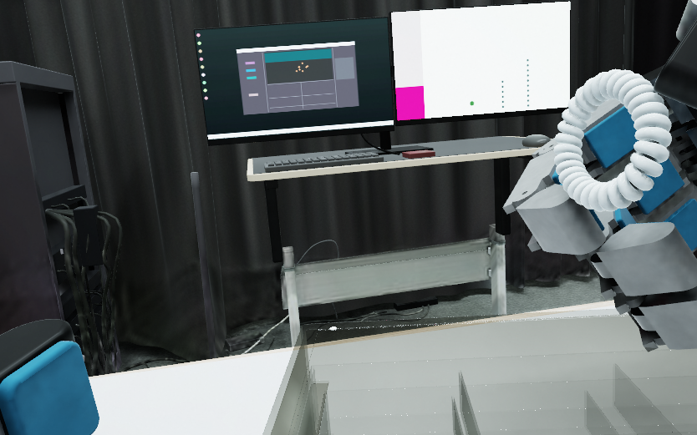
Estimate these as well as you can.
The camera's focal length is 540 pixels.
distance from camera to the point at (587,193)? Use a full sentence.
The point at (587,193) sits 0.20 metres from the camera.

Need the camera-distance difference: the point at (120,148) minus the point at (648,157). Use a full sentence.
Along the optical axis, the point at (120,148) is offset behind the point at (648,157) by 1.73 metres.

how about the point at (499,261), is it farther than 2.8 metres from the camera
no

Which object has the greater depth, the point at (160,212) or the point at (462,153)? Use a full sentence.
For the point at (160,212) versus the point at (462,153), the deeper object is the point at (160,212).

Now find how far the point at (160,212) is from the point at (587,193). Use a full sentence.
The actual distance between the point at (587,193) and the point at (160,212) is close to 1.81 metres.

distance from camera to the point at (208,179)? Use a full sentence.
Looking through the camera, the point at (208,179) is about 1.97 metres away.

Any idea how far the point at (499,261) is from the point at (462,153)? Use a full sentence.
From the point at (499,261) to the point at (462,153) it is 0.62 metres.

